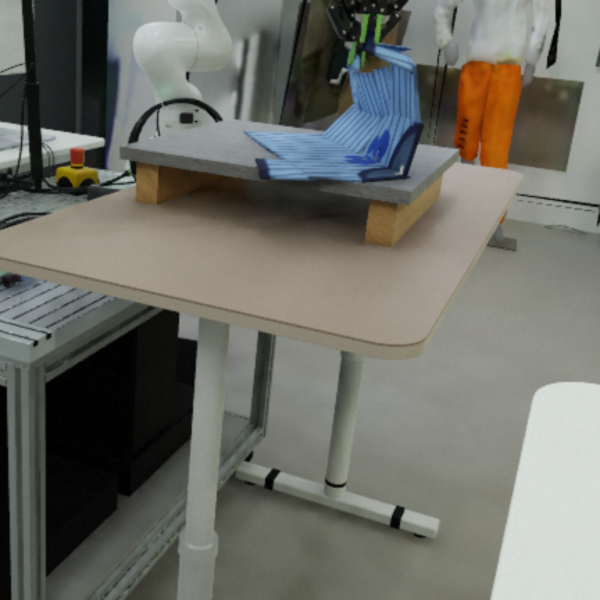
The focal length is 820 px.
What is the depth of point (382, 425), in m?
2.580
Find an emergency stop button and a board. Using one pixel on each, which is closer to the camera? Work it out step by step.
Emergency stop button: at (68, 179), depth ≈ 195.8 cm
Board: at (181, 153), depth ≈ 127.9 cm
Compare the depths: 127.9 < 195.8
Answer: board
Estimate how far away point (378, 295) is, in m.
0.991
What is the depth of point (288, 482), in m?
2.157
